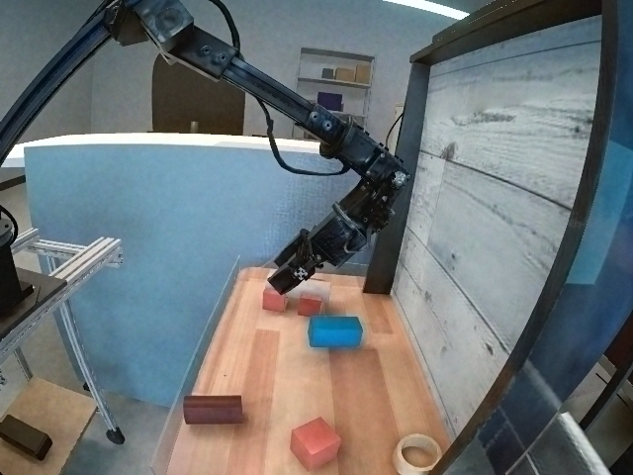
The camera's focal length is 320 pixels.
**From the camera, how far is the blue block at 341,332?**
14.2 in

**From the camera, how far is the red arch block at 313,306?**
16.4 in

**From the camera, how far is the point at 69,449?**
16.8 in

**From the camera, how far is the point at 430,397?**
11.8 in

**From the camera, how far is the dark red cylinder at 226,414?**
9.3 in

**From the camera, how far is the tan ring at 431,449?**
9.0 in

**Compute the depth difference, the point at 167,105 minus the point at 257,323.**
35.6 in

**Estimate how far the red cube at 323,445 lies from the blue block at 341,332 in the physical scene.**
6.4 in

